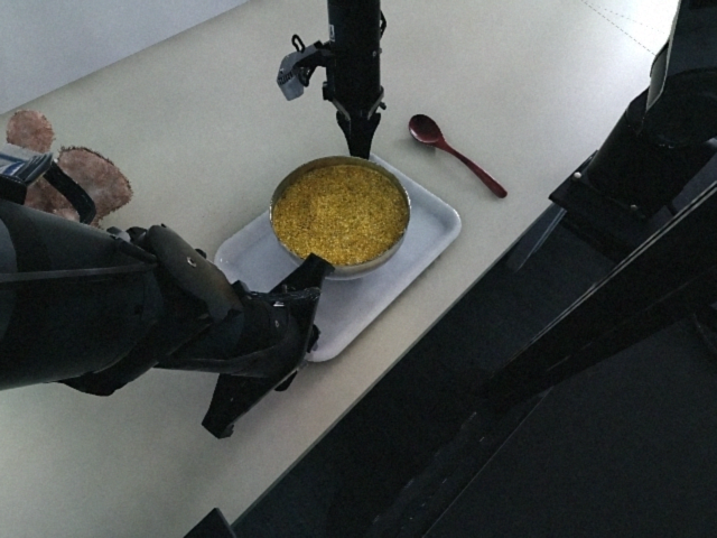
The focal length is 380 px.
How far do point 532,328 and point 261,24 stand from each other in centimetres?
109.6

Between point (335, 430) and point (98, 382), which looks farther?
point (335, 430)

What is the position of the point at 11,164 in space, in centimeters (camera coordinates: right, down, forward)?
(-38.5, -11.6, 42.2)

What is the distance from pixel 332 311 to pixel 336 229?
9.1 cm

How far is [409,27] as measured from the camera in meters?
0.710

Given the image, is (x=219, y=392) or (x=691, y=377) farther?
(x=691, y=377)

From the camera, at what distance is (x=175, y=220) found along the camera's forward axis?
0.494 m

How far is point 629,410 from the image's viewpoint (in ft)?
1.233

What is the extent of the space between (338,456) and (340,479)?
53 millimetres

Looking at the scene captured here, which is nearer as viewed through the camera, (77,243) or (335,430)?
(77,243)

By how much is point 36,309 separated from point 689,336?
546mm

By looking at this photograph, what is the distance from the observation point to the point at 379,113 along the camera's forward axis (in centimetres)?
47.3

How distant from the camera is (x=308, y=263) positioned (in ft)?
1.075

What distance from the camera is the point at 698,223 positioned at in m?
0.133

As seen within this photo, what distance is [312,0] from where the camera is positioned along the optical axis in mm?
761

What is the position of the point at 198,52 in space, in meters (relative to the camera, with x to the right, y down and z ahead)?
(-0.284, -0.386, 0.677)

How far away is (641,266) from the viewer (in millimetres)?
160
